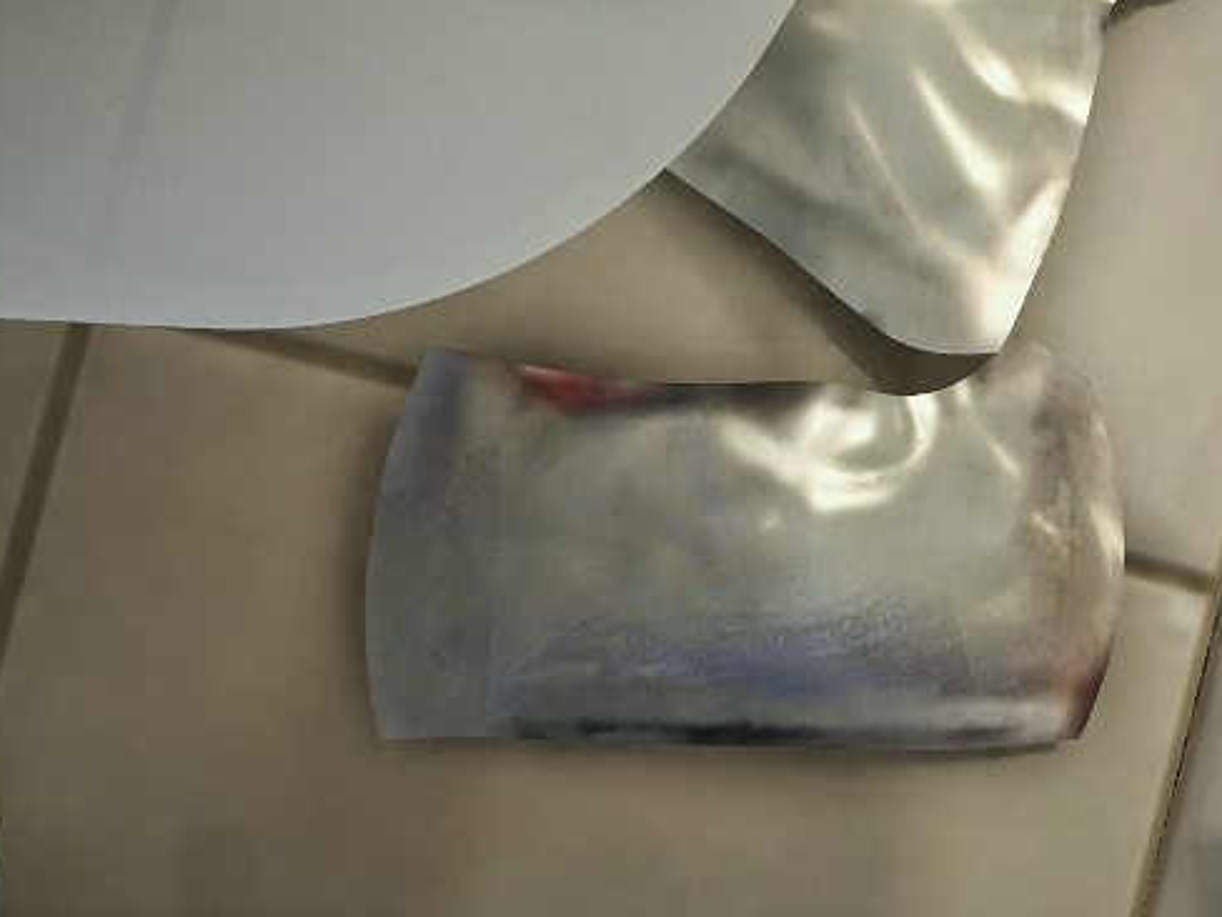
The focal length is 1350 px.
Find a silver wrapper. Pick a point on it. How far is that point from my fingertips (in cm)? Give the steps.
Where the fingertips would meet: at (761, 759), depth ≈ 8.7 cm
Silver wrapper: at (584, 514), depth ≈ 11.9 cm
Forward = object depth − fingertip depth = 11.9 − 8.7 = 3.2 cm
Right of the fingertips ≈ -1.6 cm
Down from the fingertips ≈ -1.1 cm
Total distance = √(forward² + right² + down²) = √(3.2² + (-1.6)² + (-1.1)²) = 3.7 cm
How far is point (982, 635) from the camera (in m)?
0.118
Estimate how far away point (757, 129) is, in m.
0.122
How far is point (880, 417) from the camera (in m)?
0.120
